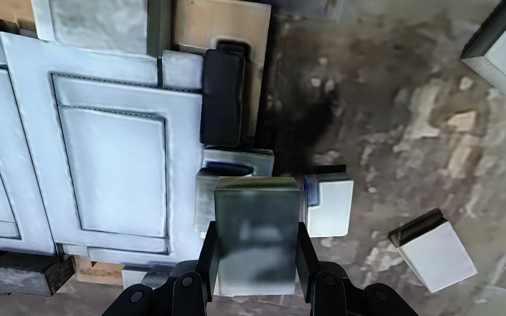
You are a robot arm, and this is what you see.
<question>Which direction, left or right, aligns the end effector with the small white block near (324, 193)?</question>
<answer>Right</answer>
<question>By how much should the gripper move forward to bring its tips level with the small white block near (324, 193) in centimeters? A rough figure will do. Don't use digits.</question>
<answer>Five centimetres</answer>
